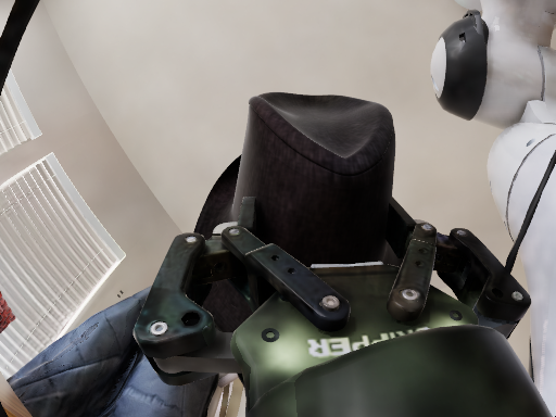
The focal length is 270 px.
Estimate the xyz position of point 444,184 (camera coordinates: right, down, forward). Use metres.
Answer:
(1.060, -0.155, 1.501)

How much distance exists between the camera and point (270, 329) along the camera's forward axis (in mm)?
72

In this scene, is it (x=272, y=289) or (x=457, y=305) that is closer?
(x=457, y=305)

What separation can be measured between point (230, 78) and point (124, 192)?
44.38 inches

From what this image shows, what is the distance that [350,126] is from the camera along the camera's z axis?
0.565 ft

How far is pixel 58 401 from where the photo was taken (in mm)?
219

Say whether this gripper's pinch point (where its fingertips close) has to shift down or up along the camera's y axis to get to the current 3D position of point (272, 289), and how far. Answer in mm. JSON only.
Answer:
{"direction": "down", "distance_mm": 34}

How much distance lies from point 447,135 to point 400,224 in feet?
5.201

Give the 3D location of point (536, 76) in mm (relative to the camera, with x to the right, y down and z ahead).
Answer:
(236, -120, 145)

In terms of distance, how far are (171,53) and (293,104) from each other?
1.604m

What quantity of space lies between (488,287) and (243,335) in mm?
89

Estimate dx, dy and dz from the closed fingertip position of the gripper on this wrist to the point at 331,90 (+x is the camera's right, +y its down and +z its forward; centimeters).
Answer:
(27.0, -64.4, 120.4)

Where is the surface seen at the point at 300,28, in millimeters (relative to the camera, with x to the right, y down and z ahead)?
(118, -953, 1221)

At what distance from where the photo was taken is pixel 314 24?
119.3 cm

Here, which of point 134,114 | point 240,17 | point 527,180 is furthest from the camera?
point 134,114

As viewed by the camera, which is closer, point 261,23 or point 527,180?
point 527,180

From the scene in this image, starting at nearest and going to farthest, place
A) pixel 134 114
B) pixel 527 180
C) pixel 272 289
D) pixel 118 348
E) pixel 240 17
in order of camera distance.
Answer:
pixel 272 289
pixel 527 180
pixel 118 348
pixel 240 17
pixel 134 114

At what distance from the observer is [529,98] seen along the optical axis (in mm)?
158

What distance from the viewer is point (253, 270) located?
95mm

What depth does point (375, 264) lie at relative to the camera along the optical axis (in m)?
0.100

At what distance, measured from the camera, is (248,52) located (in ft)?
4.413

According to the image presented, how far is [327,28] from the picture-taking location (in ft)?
3.914

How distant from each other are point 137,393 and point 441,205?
6.061 ft

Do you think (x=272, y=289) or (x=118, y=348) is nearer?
(x=272, y=289)

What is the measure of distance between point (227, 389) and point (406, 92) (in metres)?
1.523

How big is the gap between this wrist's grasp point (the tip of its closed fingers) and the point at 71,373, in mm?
417

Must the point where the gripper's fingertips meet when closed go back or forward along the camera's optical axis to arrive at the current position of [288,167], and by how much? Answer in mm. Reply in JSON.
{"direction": "back", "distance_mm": 36}
